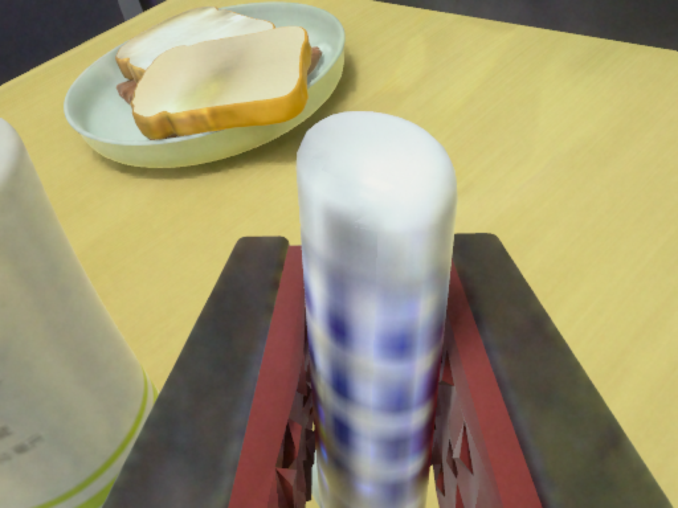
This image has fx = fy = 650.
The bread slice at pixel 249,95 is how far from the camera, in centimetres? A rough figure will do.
Its depth is about 38 cm.
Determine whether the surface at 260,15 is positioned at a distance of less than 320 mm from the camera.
No.
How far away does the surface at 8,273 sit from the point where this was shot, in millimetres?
Estimated at 125 mm.
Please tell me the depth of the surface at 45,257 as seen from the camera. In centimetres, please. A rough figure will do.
Its depth is about 14 cm.
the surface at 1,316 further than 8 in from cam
No.
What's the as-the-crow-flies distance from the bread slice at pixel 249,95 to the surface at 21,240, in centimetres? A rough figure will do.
I get 27 cm.
